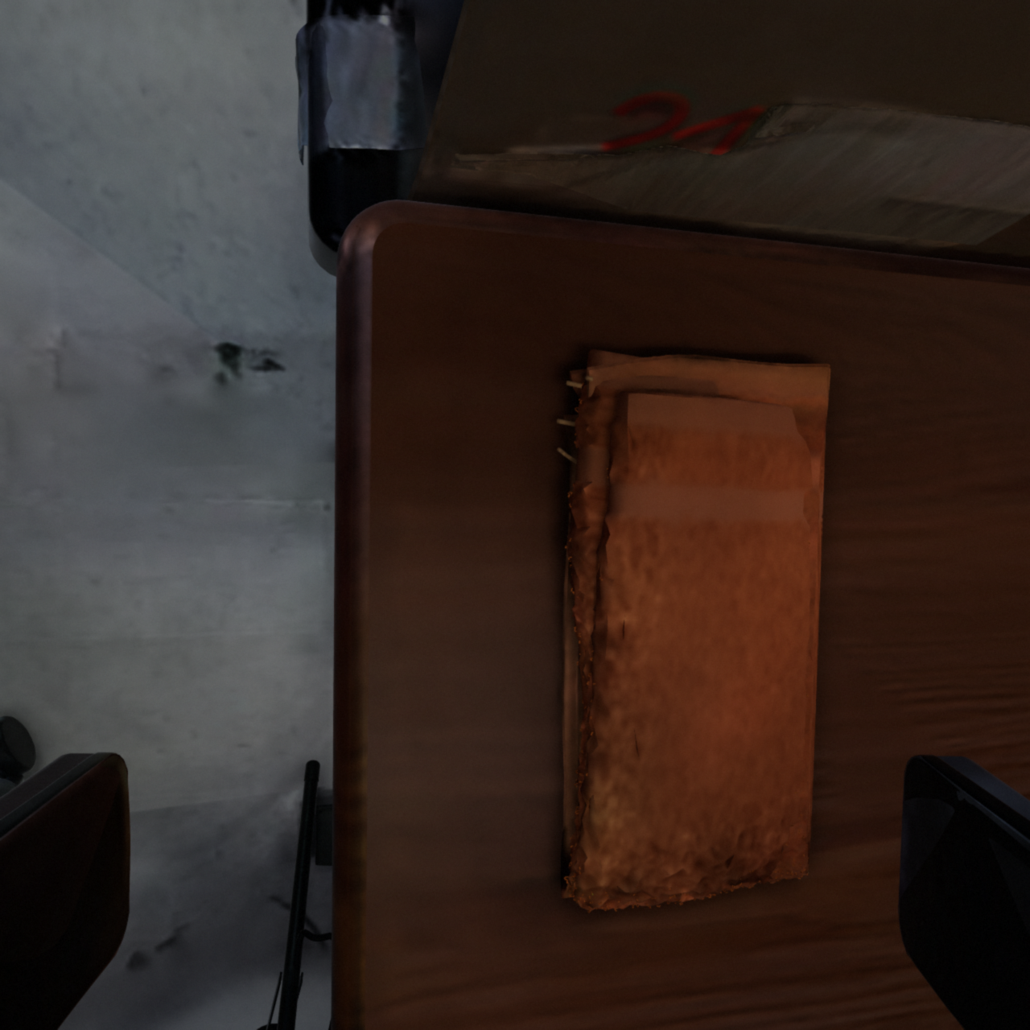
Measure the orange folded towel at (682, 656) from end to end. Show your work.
Real span ≈ 16.6 cm
Edges: (672, 901), (695, 355)
Span in the image = √((695 - 672)² + (901 - 355)²) = 546 px
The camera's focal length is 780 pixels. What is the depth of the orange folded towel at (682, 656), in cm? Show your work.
Depth = focal length · real span / span in the image = 780 · 16.6 / 546 = 23.7 cm
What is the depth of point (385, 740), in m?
0.227
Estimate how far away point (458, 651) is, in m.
0.231
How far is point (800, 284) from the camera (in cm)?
25.3
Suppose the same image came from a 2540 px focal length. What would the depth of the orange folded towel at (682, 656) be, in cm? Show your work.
Depth = focal length · real span / span in the image = 2540 · 16.6 / 546 = 77.2 cm
